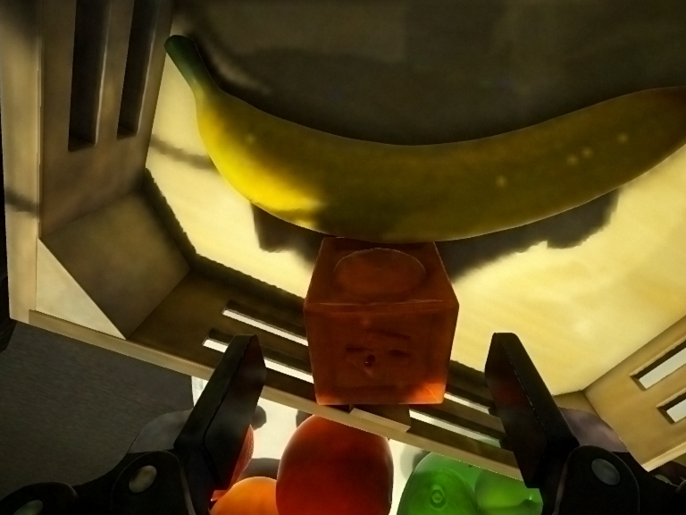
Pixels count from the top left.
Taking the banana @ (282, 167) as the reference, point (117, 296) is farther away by 2.6 cm.
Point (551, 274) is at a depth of 15.1 cm.
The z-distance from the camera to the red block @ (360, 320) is 11.2 cm.
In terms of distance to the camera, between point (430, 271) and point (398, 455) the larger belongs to point (398, 455).
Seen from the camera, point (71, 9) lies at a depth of 8.1 cm.
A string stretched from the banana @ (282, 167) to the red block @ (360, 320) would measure 5.8 cm.
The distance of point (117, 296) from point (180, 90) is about 8.2 cm.
